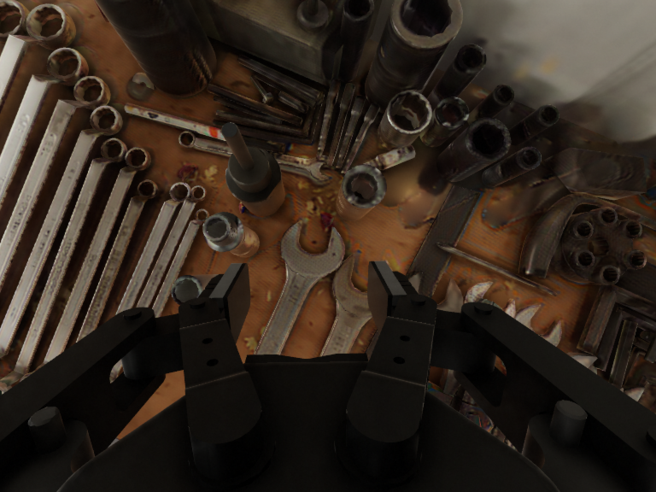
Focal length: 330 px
As the crow flies, the deep socket located at (362, 197) to the silver open end wrench located at (296, 284) is 9.0 cm.
distance from the spot at pixel (311, 222) to the spot at pixel (66, 248) is roughly 19.9 cm
Taking depth into account, the spot at pixel (215, 156) and the spot at pixel (321, 65) are 11.6 cm apart.
The silver open end wrench located at (296, 284) has a depth from the camera of 27.4 cm.
Measured in 3D, the distance from the spot at pixel (176, 404) to the spot at pixel (325, 288) is 21.5 cm.
In camera coordinates, the deep socket located at (362, 197) has a depth of 27.7 cm.
